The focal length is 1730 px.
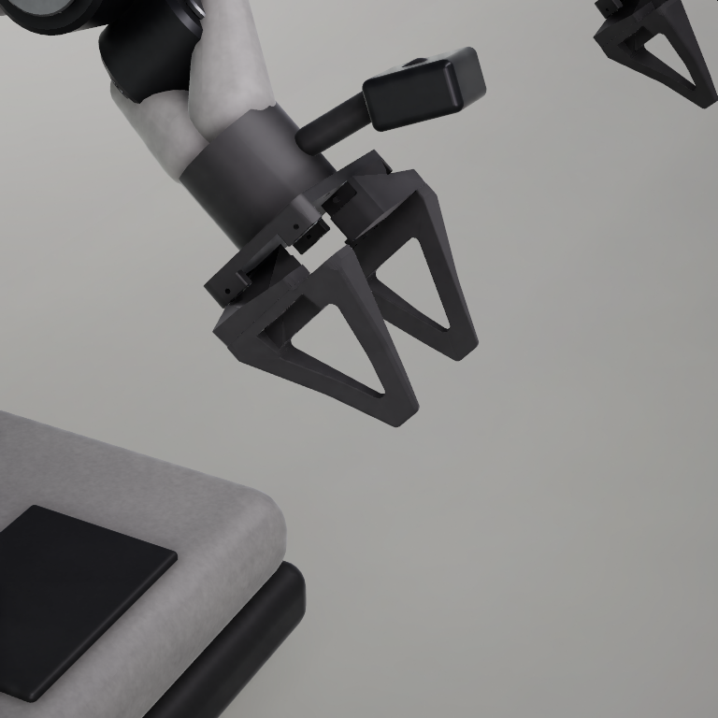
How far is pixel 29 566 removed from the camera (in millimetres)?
1410

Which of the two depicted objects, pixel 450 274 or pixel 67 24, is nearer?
pixel 67 24

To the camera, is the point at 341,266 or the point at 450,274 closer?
the point at 341,266

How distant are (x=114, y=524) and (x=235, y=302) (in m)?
0.75

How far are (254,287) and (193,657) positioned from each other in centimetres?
71.6

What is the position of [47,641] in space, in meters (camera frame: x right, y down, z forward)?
(-0.239, 0.217, 1.329)

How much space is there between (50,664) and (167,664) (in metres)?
0.11

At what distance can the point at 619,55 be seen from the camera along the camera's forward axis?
116.3 centimetres

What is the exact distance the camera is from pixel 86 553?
56.02 inches

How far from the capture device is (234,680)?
4.834ft

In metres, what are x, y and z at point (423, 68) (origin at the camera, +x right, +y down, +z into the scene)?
(0.027, -0.120, 0.717)

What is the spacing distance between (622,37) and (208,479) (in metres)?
0.58

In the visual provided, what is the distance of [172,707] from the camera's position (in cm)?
140.6

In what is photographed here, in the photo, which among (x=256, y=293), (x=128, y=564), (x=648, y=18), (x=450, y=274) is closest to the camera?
(x=256, y=293)

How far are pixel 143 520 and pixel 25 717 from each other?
0.25 m

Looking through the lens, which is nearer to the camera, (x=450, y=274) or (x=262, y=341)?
(x=262, y=341)

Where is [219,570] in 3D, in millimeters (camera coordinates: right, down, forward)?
(-116, 176, 1437)

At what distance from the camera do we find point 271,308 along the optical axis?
2.367ft

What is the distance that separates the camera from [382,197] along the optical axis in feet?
2.56

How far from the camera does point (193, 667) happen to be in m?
1.44

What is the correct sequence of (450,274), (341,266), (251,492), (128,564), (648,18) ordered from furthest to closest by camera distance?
(251,492)
(128,564)
(648,18)
(450,274)
(341,266)

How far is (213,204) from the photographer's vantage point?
765 millimetres

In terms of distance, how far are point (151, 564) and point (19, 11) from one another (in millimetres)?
717
